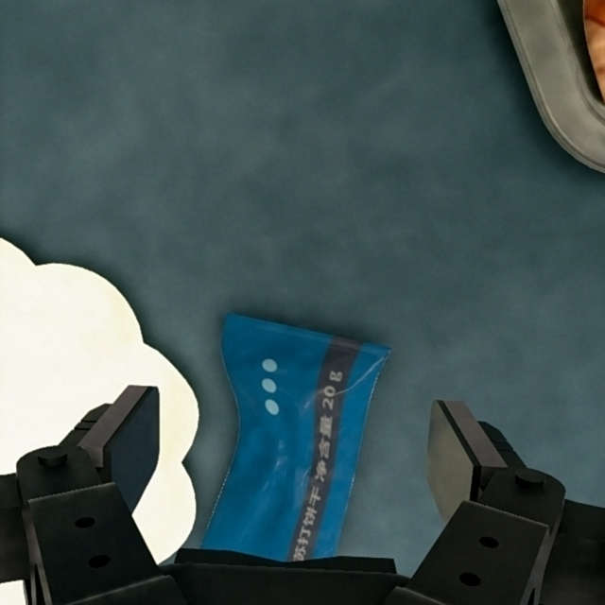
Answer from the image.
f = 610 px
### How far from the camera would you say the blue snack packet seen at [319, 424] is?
Its depth is about 8.8 in.

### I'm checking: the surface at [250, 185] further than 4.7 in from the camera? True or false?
true

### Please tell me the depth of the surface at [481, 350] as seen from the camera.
9.2 in from the camera.

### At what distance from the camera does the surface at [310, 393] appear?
The surface at [310, 393] sits about 8.7 in away.

